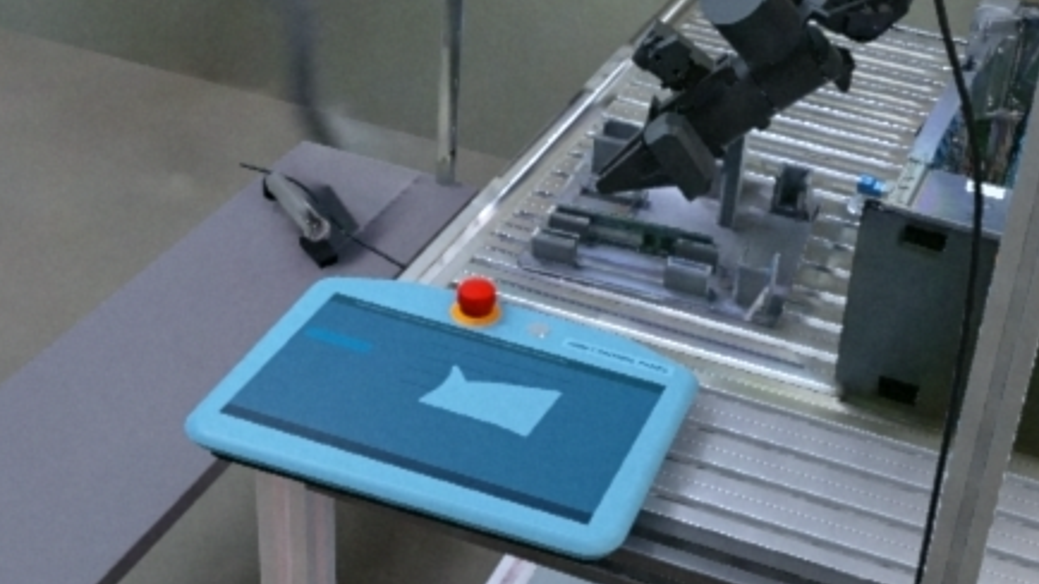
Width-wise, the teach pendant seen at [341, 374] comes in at 12 inches.
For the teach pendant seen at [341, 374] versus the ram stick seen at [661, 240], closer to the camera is the teach pendant.
